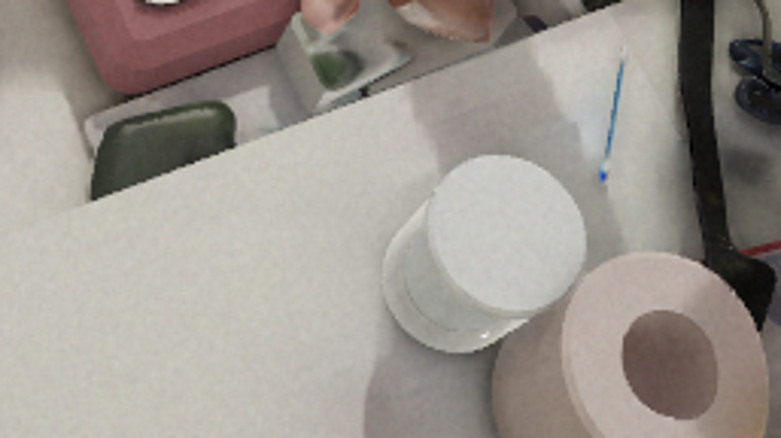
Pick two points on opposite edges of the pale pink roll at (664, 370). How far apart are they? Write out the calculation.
Physical size ≈ 12.9 cm
Edges: (492, 411), (762, 348)
Size in the image = √((762 - 492)² + (411 - 348)²) = 277 px
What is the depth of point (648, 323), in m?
0.695
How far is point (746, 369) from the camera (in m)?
0.674
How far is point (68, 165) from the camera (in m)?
0.867
